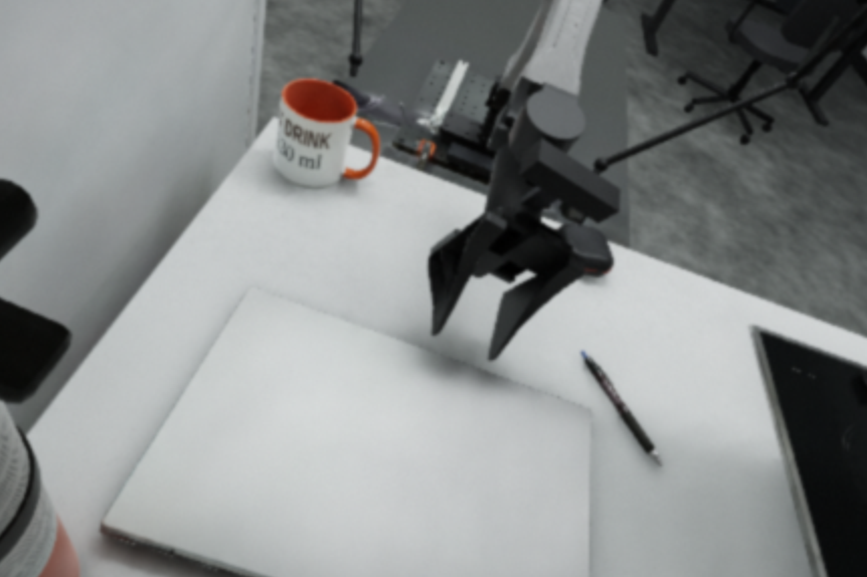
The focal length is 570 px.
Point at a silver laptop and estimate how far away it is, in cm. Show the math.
Pixel: (441, 521)
Opposite edges: (171, 408), (591, 541)
Span in pixels = sqrt((591 - 171)^2 + (541 - 408)^2) = 441 px
True span ≈ 35.5 cm
Distance from the camera = focal length * true span / span in pixels = 570 * 35.5 / 441 = 45.9 cm
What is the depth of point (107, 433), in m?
0.44
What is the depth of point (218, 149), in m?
0.80
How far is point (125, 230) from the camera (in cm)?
61.2
